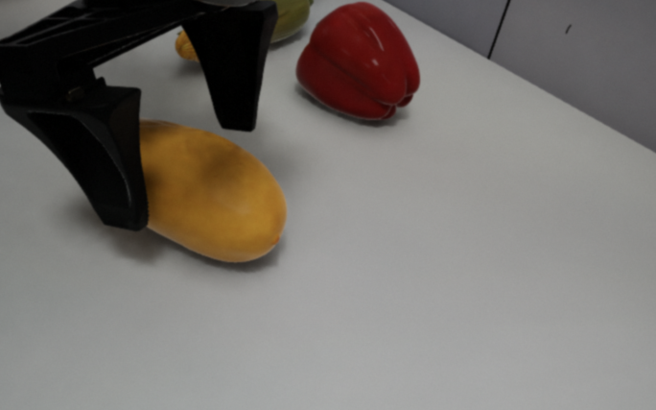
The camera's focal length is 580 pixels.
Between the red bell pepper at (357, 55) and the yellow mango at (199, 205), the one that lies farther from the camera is the red bell pepper.
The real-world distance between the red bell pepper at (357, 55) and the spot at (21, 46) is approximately 26.5 cm.
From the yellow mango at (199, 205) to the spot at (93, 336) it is 7.4 cm.
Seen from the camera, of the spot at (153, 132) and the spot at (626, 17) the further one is the spot at (626, 17).
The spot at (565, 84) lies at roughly 56.6 cm from the camera.
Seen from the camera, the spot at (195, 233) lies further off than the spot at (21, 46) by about 8.5 cm.
